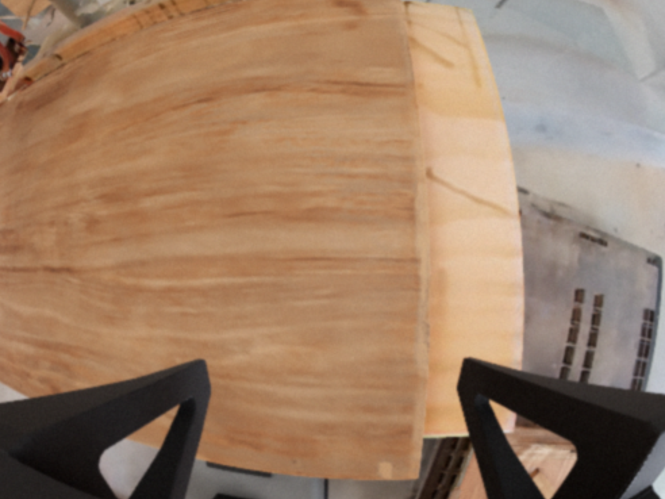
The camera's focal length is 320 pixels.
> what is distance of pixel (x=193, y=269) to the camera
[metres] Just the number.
0.165
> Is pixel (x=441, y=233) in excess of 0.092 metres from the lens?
yes
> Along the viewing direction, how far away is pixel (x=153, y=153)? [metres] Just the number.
0.181
